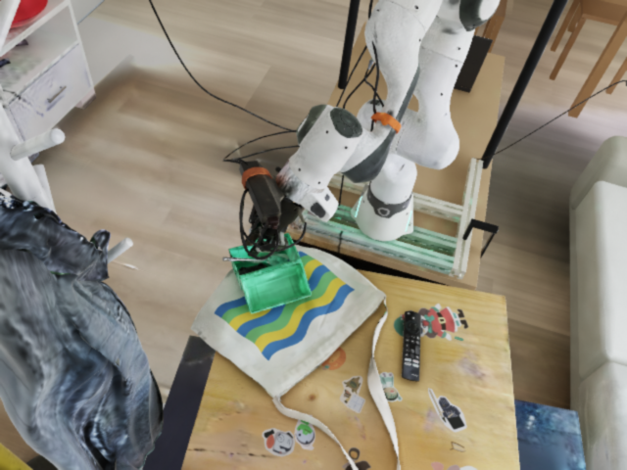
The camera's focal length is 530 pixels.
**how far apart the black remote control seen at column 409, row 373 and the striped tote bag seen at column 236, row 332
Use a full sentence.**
As the crow flies, the black remote control seen at column 409, row 373 to the striped tote bag seen at column 236, row 332 is 36 cm.

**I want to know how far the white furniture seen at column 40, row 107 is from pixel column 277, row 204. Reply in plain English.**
Straight-line distance, the white furniture seen at column 40, row 107 to pixel column 277, row 204: 209 cm.

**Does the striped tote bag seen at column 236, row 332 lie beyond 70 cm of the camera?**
yes

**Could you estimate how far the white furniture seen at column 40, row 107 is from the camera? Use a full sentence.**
Measured from the camera, the white furniture seen at column 40, row 107 is 254 cm away.

